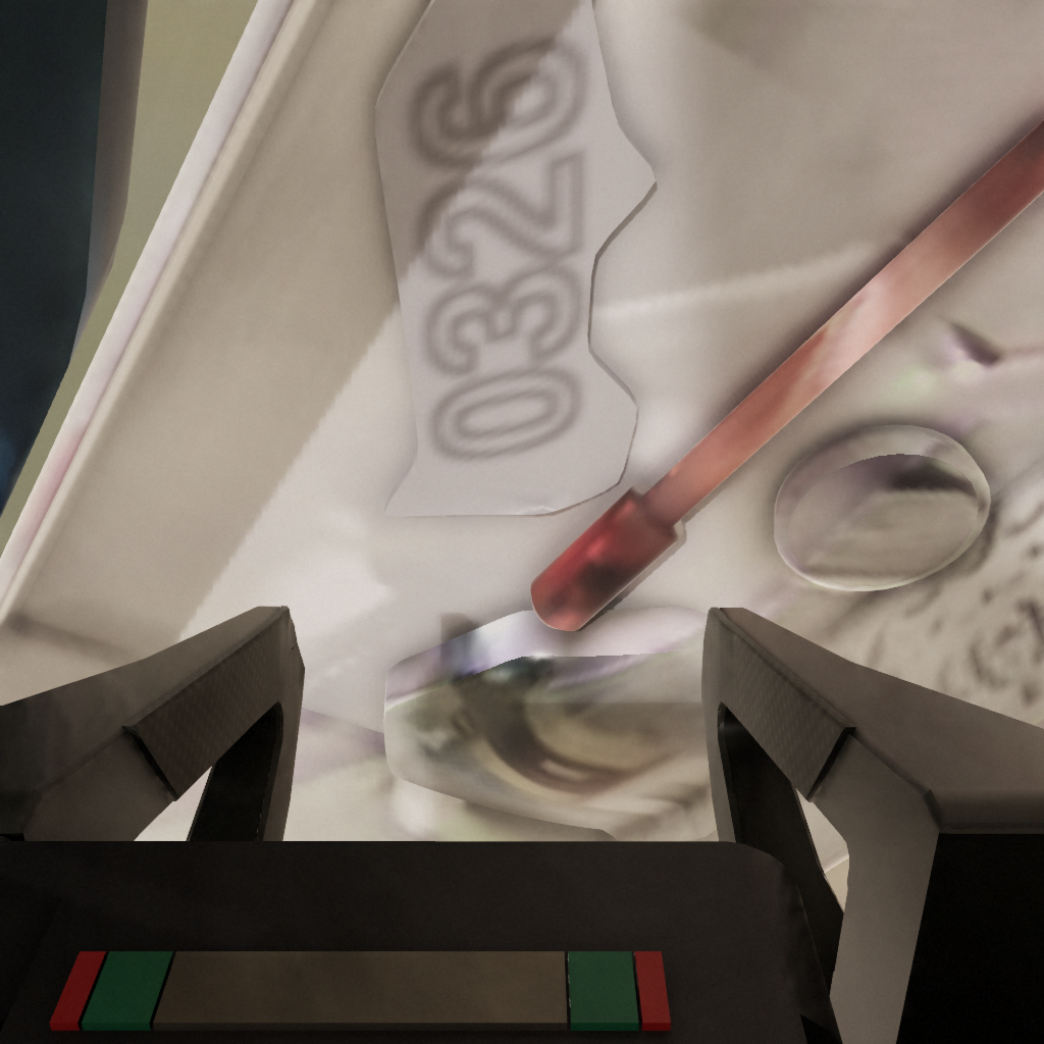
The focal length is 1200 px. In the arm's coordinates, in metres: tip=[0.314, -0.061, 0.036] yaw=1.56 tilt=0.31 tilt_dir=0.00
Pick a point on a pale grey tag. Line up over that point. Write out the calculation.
Pale grey tag: at (497, 396)
Going straight down, the gripper lands at: (505, 368)
Offset right in the image ≈ -0.002 m
Offset up in the image ≈ -0.006 m
Image right, in the arm's axes = (cos(yaw), sin(yaw)) = (cos(1.56), sin(1.56)) = (0.011, 1.000)
Image up, in the arm's axes = (-sin(yaw), cos(yaw)) = (-1.000, 0.011)
Move = offset right × image right + offset up × image up = -0.002 × (0.011, 1.000) + (-0.006) × (-1.000, 0.011) = (0.006, -0.002) m
Goal = tip + move = (0.314, -0.061) + (0.006, -0.002) = (0.320, -0.063) m
Length of the move = √(0.006² + (-0.002)²) = 0.006 m
Lined up before moving (within 0.02 m)? 0.006 < 0.02, so yes
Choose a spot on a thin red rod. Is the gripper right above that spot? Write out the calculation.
Thin red rod: at (878, 309)
Going straight down, the gripper lands at: (505, 368)
Offset right in the image ≈ 0.058 m
Offset up in the image ≈ 0.015 m
Image right, in the arm's axes = (cos(yaw), sin(yaw)) = (cos(1.56), sin(1.56)) = (0.011, 1.000)
Image up, in the arm's axes = (-sin(yaw), cos(yaw)) = (-1.000, 0.011)
Move = offset right × image right + offset up × image up = 0.058 × (0.011, 1.000) + 0.015 × (-1.000, 0.011) = (-0.014, 0.058) m
Goal = tip + move = (0.314, -0.061) + (-0.014, 0.058) = (0.300, -0.003) m
Length of the move = √((-0.014)² + 0.058²) = 0.060 m
Lined up (within 0.02 m)? 0.060 ≥ 0.02, so no
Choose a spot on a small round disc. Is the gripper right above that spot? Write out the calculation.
Small round disc: at (862, 523)
Going straight down, the gripper lands at: (505, 368)
Offset right in the image ≈ 0.065 m
Offset up in the image ≈ -0.033 m
Image right, in the arm's axes = (cos(yaw), sin(yaw)) = (cos(1.56), sin(1.56)) = (0.011, 1.000)
Image up, in the arm's axes = (-sin(yaw), cos(yaw)) = (-1.000, 0.011)
Move = offset right × image right + offset up × image up = 0.065 × (0.011, 1.000) + (-0.033) × (-1.000, 0.011) = (0.034, 0.065) m
Goal = tip + move = (0.314, -0.061) + (0.034, 0.065) = (0.348, 0.004) m
Length of the move = √(0.034² + 0.065²) = 0.073 m
Lined up (within 0.02 m)? 0.073 ≥ 0.02, so no
